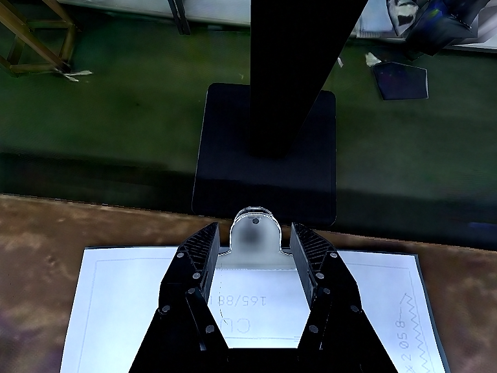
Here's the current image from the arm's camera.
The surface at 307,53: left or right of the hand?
right
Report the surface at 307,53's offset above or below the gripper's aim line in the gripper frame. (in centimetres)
up 19 cm
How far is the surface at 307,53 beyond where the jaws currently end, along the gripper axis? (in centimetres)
around 21 cm
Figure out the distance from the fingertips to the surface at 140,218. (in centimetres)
around 13 cm
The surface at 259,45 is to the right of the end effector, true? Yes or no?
yes
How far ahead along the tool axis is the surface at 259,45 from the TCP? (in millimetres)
around 208 mm
